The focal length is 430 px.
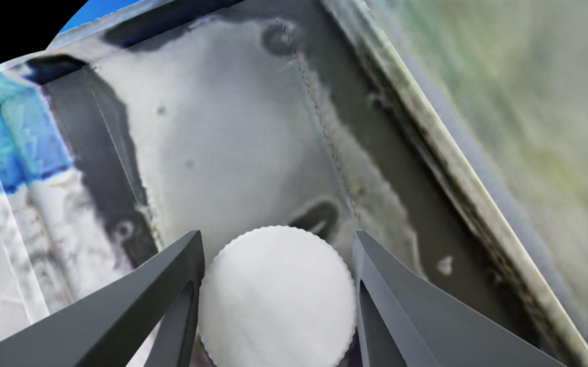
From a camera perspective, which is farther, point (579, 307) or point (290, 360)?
point (579, 307)

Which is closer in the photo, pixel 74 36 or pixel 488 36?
pixel 488 36

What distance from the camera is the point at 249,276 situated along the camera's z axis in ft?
0.400

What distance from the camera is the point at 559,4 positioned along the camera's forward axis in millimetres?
112

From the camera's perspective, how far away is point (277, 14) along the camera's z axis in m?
0.186

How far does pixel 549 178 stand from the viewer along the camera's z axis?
0.142 meters

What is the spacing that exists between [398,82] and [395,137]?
0.89 inches

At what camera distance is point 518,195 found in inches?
6.37

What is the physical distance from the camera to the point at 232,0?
184 millimetres

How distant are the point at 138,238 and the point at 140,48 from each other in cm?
8.0

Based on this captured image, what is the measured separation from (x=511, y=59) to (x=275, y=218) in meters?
0.096

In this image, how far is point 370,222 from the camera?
0.164 metres

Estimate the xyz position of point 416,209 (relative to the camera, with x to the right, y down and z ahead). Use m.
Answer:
(0.047, 0.010, 0.165)

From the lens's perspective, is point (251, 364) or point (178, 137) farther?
point (178, 137)

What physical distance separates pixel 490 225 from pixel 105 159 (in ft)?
0.479

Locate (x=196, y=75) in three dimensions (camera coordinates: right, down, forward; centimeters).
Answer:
(-4.1, -4.5, 17.7)

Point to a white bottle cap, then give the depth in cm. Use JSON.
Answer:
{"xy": [259, 310], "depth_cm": 12.0}

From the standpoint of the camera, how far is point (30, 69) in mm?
165
